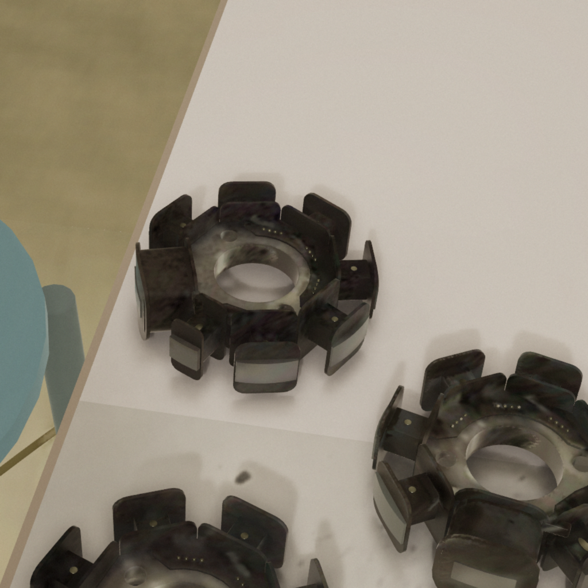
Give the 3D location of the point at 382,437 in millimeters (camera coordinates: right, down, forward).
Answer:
(27, 44, 376)

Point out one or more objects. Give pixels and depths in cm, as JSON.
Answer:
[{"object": "dark ring", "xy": [268, 355], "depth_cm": 39.5}]

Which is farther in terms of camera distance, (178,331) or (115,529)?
(178,331)

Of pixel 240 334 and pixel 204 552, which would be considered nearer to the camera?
pixel 204 552

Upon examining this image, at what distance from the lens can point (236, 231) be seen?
440 millimetres

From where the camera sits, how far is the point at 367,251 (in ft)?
1.419

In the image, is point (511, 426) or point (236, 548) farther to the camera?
point (511, 426)

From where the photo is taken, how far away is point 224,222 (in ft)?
1.453

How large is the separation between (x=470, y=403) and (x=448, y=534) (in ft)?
0.176

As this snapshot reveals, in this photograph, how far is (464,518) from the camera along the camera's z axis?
0.346 metres

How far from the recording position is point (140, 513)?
1.155 feet

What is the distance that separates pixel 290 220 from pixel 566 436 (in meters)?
0.129

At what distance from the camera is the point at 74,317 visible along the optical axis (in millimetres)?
808

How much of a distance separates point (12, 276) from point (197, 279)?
0.388m

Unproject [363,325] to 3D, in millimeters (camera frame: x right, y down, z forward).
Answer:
(24, 11, 412)

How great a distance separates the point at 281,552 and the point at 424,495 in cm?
4.5

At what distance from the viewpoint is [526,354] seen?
0.396 m

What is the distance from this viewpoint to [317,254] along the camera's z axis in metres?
0.434
